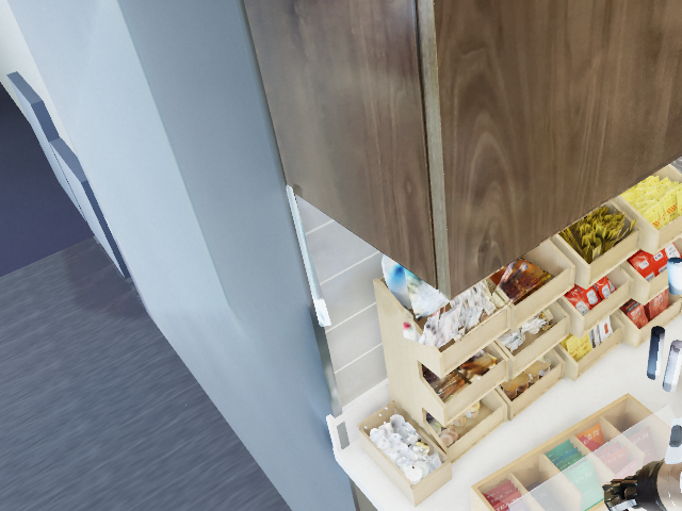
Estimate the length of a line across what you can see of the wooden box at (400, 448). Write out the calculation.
Real span ≈ 18.3 cm
Opposite edges: (370, 415), (438, 489)
Span in the image = √((438 - 370)² + (489 - 415)²) = 100 px
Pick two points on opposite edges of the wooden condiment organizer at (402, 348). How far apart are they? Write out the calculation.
Real span ≈ 22.7 cm
Opposite edges: (386, 369), (508, 372)
Span in the image = √((508 - 386)² + (372 - 369)²) = 122 px
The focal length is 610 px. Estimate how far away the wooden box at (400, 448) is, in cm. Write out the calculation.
Depth = focal length · real span / span in the image = 610 · 18.3 / 100 = 111.6 cm
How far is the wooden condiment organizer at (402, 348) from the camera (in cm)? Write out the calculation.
Depth = focal length · real span / span in the image = 610 · 22.7 / 122 = 113.5 cm
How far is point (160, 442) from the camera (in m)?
2.421
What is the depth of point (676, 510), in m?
0.768
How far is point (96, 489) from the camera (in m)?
2.289
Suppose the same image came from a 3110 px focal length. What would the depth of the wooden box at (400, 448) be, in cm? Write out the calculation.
Depth = focal length · real span / span in the image = 3110 · 18.3 / 100 = 569.1 cm
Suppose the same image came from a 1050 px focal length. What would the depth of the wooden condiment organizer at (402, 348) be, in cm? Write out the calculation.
Depth = focal length · real span / span in the image = 1050 · 22.7 / 122 = 195.4 cm
